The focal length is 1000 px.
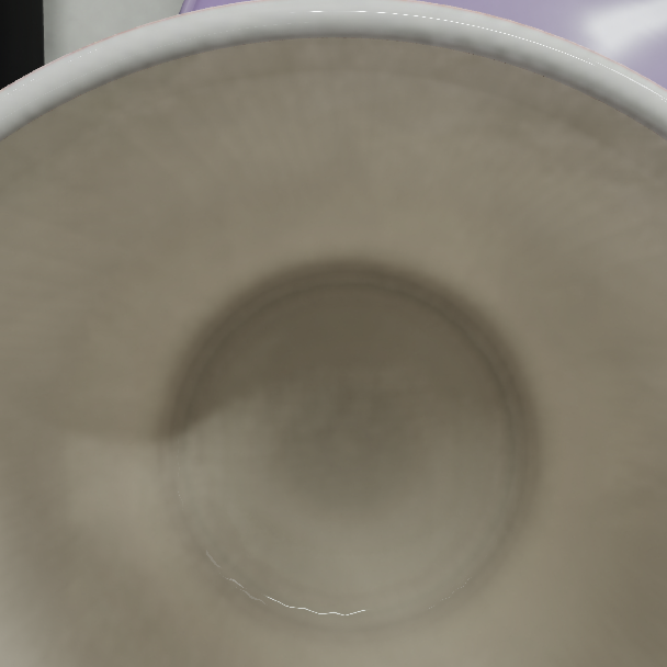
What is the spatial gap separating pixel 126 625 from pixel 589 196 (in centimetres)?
8.4

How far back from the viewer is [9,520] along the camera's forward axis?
114 mm

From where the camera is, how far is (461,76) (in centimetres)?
7.1

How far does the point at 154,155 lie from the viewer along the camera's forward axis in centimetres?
8.9

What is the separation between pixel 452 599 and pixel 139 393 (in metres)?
0.058

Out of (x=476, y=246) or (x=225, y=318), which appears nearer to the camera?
(x=476, y=246)

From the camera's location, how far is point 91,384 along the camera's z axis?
132 millimetres

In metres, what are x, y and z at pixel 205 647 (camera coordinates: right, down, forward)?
(-0.018, 0.044, 0.145)

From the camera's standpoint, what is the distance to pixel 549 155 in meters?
0.084

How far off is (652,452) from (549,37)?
6.9 cm

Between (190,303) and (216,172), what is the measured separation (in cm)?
4.5

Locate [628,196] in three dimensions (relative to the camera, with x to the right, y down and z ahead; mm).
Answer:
(24, -11, 81)

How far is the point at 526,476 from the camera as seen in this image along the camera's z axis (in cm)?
15.9

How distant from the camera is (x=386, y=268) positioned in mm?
158

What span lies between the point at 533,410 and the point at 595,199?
72 millimetres

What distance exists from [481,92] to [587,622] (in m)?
0.080

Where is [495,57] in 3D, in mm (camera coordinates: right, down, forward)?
(11, -18, 65)

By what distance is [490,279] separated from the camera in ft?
0.467

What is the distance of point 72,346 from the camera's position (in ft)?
0.397
